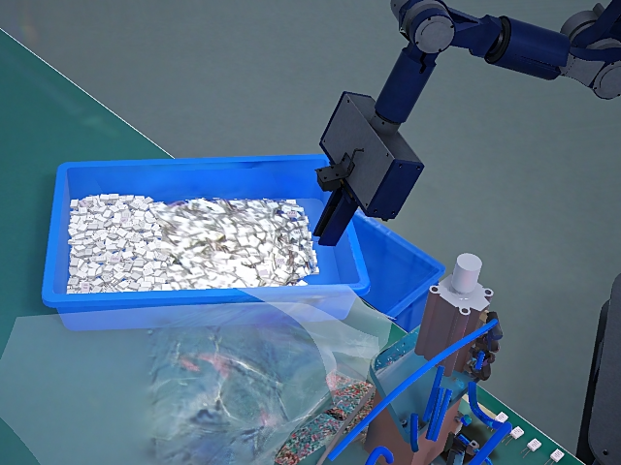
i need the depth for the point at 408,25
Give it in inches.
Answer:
39.8 inches.
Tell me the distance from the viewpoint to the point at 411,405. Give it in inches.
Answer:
35.9 inches.
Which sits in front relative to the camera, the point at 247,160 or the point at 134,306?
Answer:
The point at 134,306.
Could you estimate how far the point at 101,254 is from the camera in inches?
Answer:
49.9 inches.
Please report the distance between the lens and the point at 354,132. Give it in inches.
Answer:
42.7 inches.
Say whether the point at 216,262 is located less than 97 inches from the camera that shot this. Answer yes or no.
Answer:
Yes.
